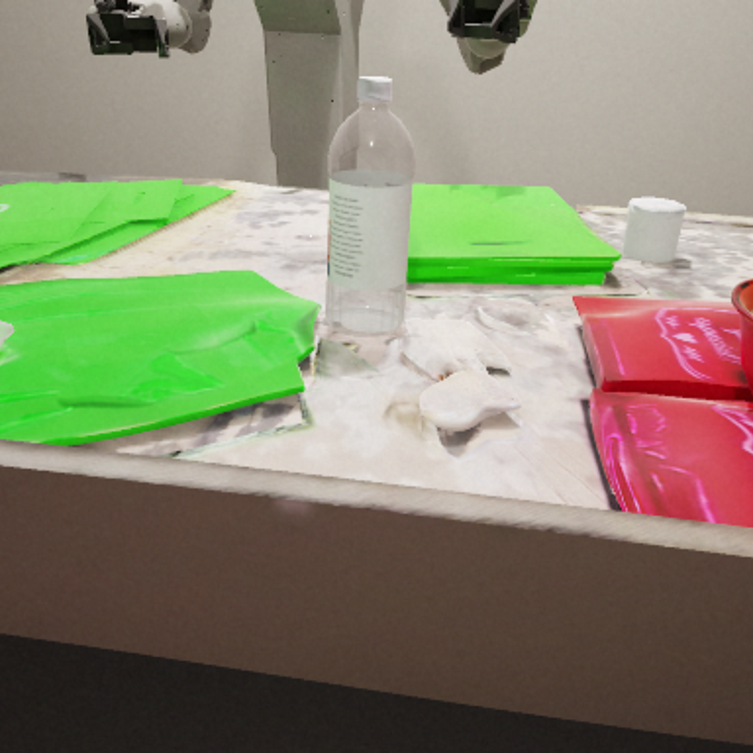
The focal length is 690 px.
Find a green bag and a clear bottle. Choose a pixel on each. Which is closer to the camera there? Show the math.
Green bag: at (114, 240), depth ≈ 92.1 cm
Clear bottle: at (371, 165), depth ≈ 61.9 cm
Compare the depths: 61.9 < 92.1
Answer: clear bottle
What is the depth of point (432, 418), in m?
0.53
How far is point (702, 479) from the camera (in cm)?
43.1
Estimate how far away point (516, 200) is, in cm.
110.9
